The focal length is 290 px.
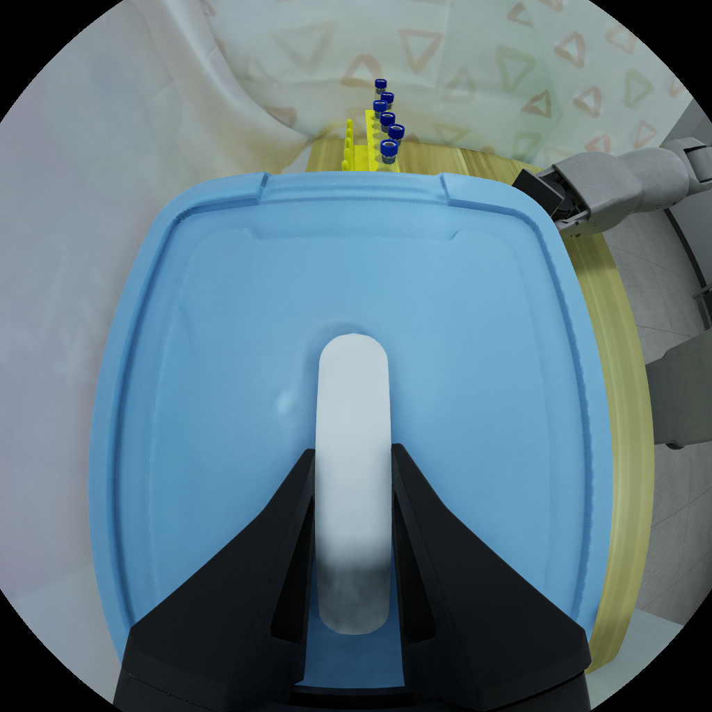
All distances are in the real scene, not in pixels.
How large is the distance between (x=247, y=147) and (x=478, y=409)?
0.542m

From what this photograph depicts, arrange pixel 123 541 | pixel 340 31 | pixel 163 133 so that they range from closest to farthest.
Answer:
pixel 123 541
pixel 163 133
pixel 340 31

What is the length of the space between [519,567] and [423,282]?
12.9cm

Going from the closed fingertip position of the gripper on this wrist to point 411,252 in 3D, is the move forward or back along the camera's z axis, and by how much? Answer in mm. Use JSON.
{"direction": "forward", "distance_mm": 34}

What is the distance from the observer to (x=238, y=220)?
13.8 centimetres

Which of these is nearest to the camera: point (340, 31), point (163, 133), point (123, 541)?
point (123, 541)

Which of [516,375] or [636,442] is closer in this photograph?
[516,375]

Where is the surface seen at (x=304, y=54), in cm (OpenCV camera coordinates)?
(-8.2, -48.2, 28.5)

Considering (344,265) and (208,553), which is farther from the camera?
(344,265)

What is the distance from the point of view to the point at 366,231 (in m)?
0.134

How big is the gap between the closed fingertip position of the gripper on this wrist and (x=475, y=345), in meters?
0.065

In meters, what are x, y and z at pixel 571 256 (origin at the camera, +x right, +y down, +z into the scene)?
(0.368, -0.170, 0.387)

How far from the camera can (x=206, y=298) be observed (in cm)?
11.9

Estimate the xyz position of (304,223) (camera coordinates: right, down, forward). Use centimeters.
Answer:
(-2.6, -6.7, 13.6)

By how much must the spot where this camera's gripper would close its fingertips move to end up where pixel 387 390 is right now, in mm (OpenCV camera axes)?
(12, -22, 5)

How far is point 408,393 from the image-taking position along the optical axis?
0.107 metres

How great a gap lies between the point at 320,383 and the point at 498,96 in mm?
598

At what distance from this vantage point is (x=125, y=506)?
0.090m

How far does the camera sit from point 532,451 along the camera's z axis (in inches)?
3.90

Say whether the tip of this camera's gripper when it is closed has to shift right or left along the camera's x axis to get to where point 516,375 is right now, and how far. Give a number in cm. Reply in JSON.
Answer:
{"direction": "right", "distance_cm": 6.7}

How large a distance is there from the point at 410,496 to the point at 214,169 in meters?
0.331

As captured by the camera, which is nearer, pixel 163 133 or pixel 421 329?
pixel 421 329

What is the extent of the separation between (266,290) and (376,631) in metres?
0.148

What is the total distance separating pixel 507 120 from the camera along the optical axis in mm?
385

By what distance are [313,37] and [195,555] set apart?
0.593 metres

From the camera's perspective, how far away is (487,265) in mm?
126

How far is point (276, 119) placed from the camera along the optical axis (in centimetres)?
41.4
